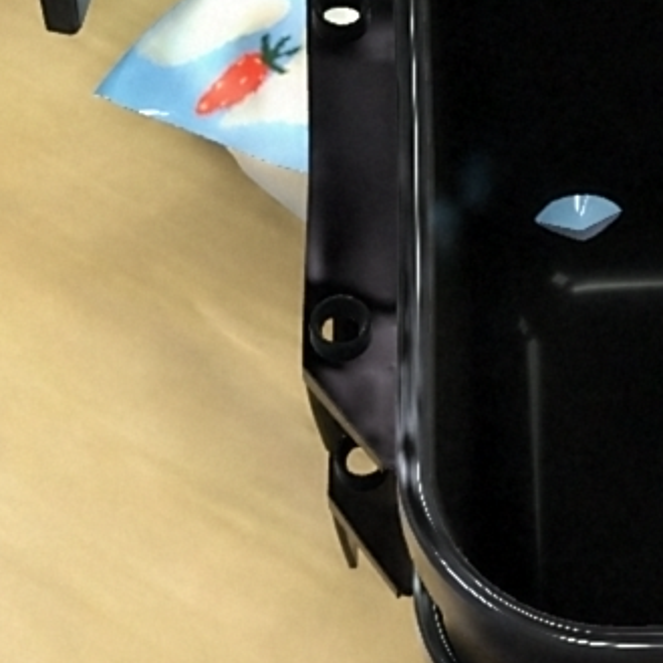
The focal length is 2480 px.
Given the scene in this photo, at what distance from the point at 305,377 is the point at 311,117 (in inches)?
2.03

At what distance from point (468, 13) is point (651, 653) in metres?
0.182

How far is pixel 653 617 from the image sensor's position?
22.09 inches

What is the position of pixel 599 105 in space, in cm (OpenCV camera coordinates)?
(6.1, -5.1, 56.4)

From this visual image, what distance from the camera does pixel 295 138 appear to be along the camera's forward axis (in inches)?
25.32

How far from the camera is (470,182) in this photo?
0.560 m

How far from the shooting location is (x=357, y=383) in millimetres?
414

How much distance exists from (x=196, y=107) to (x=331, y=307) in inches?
10.03

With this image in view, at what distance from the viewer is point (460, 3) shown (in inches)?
20.25

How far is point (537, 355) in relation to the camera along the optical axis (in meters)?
0.598

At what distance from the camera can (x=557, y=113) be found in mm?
566

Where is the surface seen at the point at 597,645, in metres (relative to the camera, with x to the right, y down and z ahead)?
(0.041, 0.049, 0.383)

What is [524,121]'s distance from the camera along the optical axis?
0.564 meters

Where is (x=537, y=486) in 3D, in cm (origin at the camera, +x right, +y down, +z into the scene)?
(4.8, 3.6, 57.9)

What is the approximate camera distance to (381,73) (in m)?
0.447
